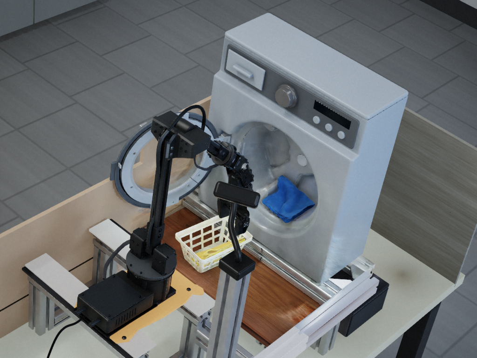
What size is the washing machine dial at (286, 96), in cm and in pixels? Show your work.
Physical size ≈ 4.6 cm
Edge pixels: (286, 83), (286, 107)
Apparent size = 107 − 83 = 24 px
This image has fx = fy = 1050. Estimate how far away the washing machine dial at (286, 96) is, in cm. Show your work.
Depth = focal length × physical size ÷ apparent size = 1050 × 4.6 ÷ 24 = 201.2 cm
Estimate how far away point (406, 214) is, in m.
2.512
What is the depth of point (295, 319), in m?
2.216
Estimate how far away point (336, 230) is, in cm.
216.1
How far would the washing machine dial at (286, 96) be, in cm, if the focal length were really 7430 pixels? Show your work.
Depth = focal length × physical size ÷ apparent size = 7430 × 4.6 ÷ 24 = 1424.1 cm
